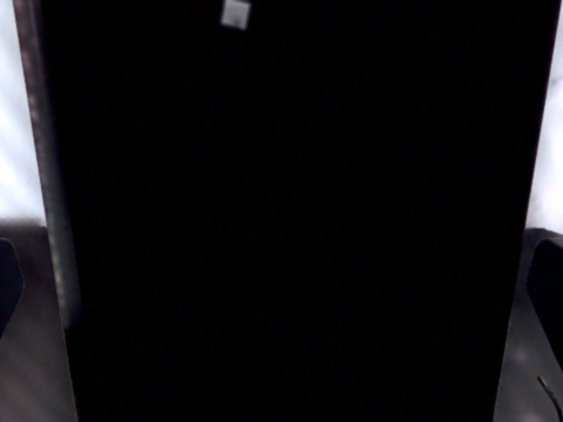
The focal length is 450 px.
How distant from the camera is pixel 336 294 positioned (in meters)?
0.07

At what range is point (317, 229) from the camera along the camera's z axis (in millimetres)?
70

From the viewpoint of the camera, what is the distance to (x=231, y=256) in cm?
7.1

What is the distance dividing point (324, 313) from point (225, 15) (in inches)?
1.89

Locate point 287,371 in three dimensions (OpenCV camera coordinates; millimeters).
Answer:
(1, 28, 77)

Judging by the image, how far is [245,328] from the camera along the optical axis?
75 mm

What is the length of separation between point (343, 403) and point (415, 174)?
4.2cm

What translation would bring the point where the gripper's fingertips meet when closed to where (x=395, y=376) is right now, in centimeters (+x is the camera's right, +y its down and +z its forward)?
(2.1, 1.9, 0.1)

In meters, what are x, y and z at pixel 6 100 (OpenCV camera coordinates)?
(-0.047, -0.019, 0.077)

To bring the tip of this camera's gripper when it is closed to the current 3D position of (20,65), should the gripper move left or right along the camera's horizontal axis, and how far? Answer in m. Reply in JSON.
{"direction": "left", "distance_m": 0.042}

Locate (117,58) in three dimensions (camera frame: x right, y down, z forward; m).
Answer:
(-0.023, -0.022, 0.063)

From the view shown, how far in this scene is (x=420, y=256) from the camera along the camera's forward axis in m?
0.07

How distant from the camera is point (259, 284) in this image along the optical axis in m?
0.07

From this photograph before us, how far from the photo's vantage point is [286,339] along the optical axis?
75 mm

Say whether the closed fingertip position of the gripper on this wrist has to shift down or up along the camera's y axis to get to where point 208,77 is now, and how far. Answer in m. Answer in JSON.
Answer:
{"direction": "up", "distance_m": 0.028}

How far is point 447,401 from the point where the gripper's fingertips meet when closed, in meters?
0.04

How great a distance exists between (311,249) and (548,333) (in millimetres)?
40

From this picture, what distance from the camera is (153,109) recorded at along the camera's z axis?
0.07 metres

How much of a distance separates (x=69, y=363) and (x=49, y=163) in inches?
1.38

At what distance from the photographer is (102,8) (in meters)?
0.06

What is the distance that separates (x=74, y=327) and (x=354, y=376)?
0.05 m
